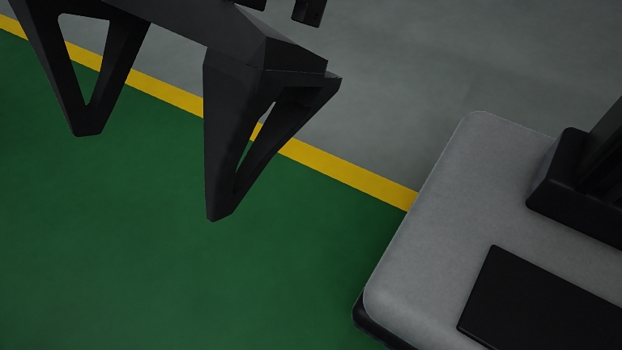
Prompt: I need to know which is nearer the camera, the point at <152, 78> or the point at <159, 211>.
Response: the point at <159, 211>

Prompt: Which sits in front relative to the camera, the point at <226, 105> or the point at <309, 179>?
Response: the point at <226, 105>

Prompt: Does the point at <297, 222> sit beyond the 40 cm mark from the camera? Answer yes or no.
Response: yes

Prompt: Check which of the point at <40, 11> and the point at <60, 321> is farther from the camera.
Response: the point at <60, 321>

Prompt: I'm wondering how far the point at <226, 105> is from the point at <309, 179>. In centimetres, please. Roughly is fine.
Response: 81 cm

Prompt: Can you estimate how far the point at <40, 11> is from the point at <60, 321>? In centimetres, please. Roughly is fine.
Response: 81 cm

